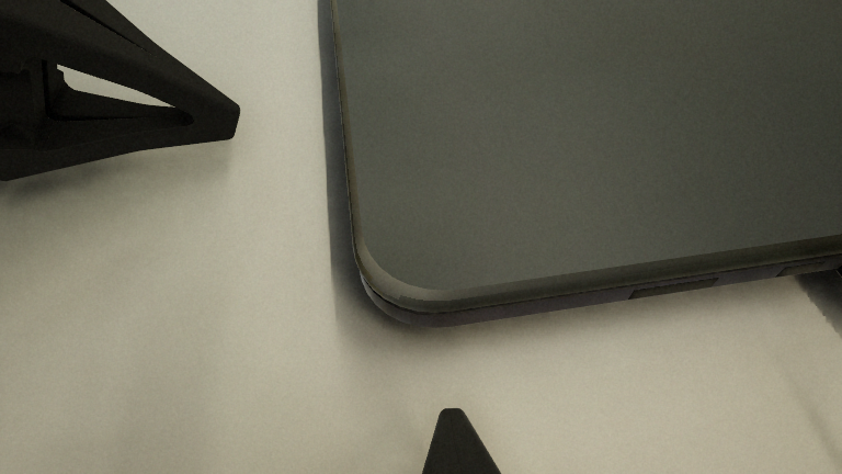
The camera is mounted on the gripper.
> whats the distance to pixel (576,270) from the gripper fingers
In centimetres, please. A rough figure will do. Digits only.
5
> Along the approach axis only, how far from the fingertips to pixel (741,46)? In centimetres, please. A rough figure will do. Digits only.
13
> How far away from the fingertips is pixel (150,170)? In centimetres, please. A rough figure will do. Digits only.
16
